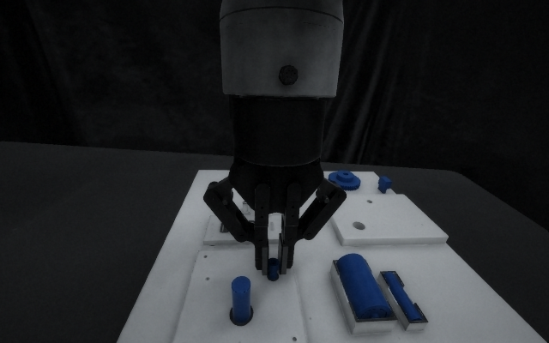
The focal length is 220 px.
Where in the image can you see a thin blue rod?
[394, 283]

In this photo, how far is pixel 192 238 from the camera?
0.966ft

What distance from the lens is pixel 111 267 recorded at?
0.257m

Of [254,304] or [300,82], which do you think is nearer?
[300,82]

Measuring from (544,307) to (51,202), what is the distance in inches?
26.16

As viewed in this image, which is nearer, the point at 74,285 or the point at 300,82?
the point at 300,82

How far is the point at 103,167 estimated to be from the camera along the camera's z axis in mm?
465

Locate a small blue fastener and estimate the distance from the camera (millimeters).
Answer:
(274,267), 230 millimeters

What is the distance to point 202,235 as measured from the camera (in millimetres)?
301

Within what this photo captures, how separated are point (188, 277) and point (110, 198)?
0.763 feet

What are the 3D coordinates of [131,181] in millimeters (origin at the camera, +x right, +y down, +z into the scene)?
(-272, 19, 424)

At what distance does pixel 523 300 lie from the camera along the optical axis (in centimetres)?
24.8

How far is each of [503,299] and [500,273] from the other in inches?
2.07

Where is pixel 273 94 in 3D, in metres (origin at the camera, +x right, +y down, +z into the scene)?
(-0.001, -0.047, 0.137)

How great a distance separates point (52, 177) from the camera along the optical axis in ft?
1.376

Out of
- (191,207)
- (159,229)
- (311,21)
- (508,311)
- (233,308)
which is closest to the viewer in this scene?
(311,21)

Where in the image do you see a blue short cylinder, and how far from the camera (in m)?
[244, 288], 0.183 m

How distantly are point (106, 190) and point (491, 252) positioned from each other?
23.91 inches

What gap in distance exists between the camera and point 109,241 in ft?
0.955

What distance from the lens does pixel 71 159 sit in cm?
49.2

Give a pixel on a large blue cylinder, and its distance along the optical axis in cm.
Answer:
[364, 281], 21.3 cm
